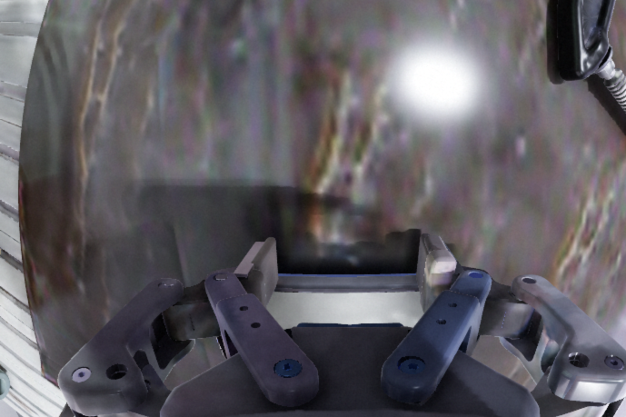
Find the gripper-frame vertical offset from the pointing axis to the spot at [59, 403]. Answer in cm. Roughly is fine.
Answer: down 19 cm
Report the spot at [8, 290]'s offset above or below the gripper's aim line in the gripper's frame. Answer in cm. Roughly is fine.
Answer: down 5 cm
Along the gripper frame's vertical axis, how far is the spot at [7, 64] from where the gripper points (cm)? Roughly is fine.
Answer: up 13 cm
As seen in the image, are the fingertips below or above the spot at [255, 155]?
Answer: below
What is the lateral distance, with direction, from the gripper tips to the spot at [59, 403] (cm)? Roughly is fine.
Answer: left 30 cm
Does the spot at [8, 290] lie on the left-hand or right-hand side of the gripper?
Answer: left
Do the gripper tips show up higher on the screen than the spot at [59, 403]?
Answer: yes
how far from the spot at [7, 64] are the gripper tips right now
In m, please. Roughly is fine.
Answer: roughly 0.28 m
